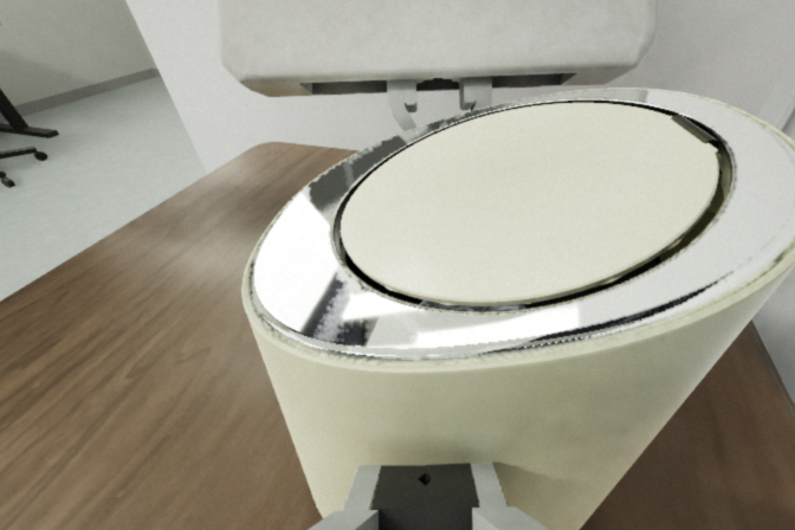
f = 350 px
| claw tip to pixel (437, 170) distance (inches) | 3 |
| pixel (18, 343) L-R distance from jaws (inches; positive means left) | +12 |
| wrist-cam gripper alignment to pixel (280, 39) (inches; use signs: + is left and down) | [+3, -6] |
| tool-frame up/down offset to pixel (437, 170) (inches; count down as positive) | -3 |
